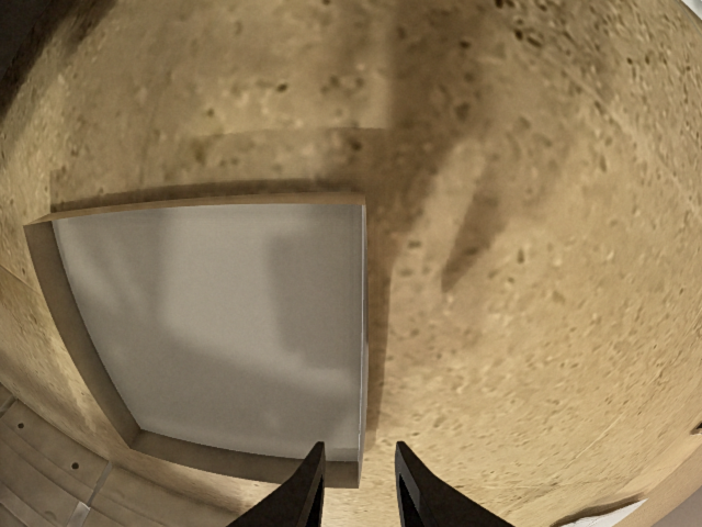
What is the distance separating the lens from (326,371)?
17.0cm

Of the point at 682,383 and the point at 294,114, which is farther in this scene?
the point at 682,383

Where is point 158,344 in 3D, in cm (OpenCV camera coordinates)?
(-12.1, 5.1, 16.9)

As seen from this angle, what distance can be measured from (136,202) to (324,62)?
0.113 m

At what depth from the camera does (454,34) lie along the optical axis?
0.101 metres

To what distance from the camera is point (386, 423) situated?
7.49 inches

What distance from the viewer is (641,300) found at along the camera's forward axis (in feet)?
0.487

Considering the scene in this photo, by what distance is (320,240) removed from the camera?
0.139 meters

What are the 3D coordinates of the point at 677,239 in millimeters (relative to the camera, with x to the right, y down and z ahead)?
(217, -16, 130)

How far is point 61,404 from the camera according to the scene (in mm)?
227

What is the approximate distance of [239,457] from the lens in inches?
8.21

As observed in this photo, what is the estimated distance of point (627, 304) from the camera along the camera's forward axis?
0.150 m

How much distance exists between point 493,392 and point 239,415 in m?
0.170

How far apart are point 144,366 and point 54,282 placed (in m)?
0.086

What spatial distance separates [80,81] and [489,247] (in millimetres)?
231

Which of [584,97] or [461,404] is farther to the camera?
[461,404]

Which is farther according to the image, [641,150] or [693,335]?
[693,335]
